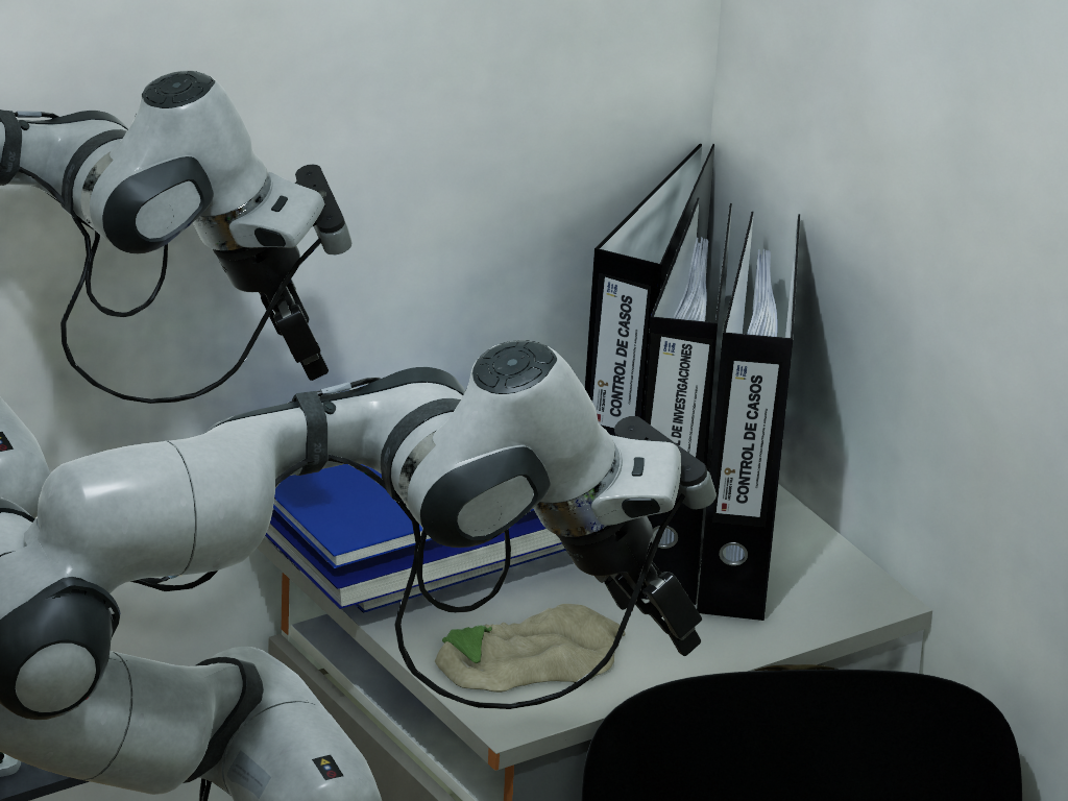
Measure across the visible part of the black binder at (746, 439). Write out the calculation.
True span: about 39.8 cm
Opposite edges: (729, 616), (766, 250)
Span in pixels = sqrt((766 - 729)^2 + (616 - 250)^2) = 368 px
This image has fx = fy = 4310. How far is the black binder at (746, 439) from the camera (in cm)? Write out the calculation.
Distance = focal length * true span / span in pixels = 4310 * 39.8 / 368 = 466.1 cm
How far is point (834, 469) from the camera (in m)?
4.77
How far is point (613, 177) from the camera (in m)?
4.79
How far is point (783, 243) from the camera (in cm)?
475.5
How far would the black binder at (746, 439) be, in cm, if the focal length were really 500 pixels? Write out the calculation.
Distance = focal length * true span / span in pixels = 500 * 39.8 / 368 = 54.1 cm
